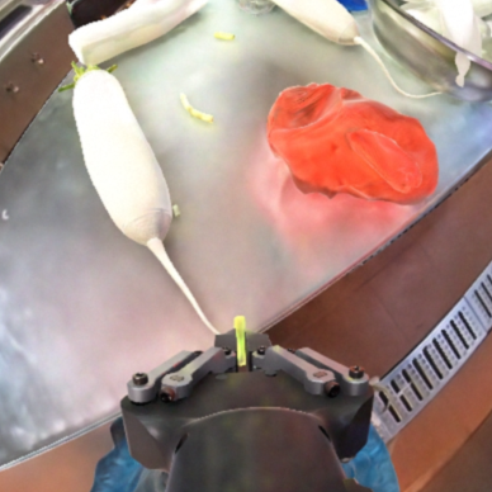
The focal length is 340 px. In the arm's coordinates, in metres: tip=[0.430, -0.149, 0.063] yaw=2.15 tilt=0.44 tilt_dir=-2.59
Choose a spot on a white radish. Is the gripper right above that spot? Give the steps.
White radish: pixel (116, 160)
Spot straight below the gripper: (236, 340)
Gap right in the image ~ -0.100 m
Gap up in the image ~ 0.137 m
Image right, in the arm's axes = (cos(yaw), sin(yaw)) = (cos(2.15), sin(2.15)) = (-0.547, 0.837)
Image up, in the arm's axes = (-sin(yaw), cos(yaw)) = (-0.837, -0.547)
Move = gap right * image right + gap up * image up = -0.100 * (-0.547, 0.837) + 0.137 * (-0.837, -0.547) = (-0.060, -0.159) m
New position = tip + move = (0.430, -0.149) + (-0.060, -0.159) = (0.370, -0.308) m
Length of the move = sqrt((-0.060)**2 + (-0.159)**2) = 0.170 m
Lined up (within 0.02 m)? 0.170 >= 0.02, so no
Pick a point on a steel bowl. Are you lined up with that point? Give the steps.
Steel bowl: pixel (482, 77)
Spot straight below the gripper: (236, 340)
Gap right in the image ~ 0.332 m
Gap up in the image ~ 0.283 m
Image right, in the arm's axes = (cos(yaw), sin(yaw)) = (cos(2.15), sin(2.15)) = (-0.547, 0.837)
Image up, in the arm's axes = (-sin(yaw), cos(yaw)) = (-0.837, -0.547)
Move = gap right * image right + gap up * image up = 0.332 * (-0.547, 0.837) + 0.283 * (-0.837, -0.547) = (-0.418, 0.123) m
New position = tip + move = (0.430, -0.149) + (-0.418, 0.123) = (0.012, -0.026) m
Length of the move = sqrt((-0.418)**2 + 0.123**2) = 0.436 m
Lined up (within 0.02 m)? 0.436 >= 0.02, so no
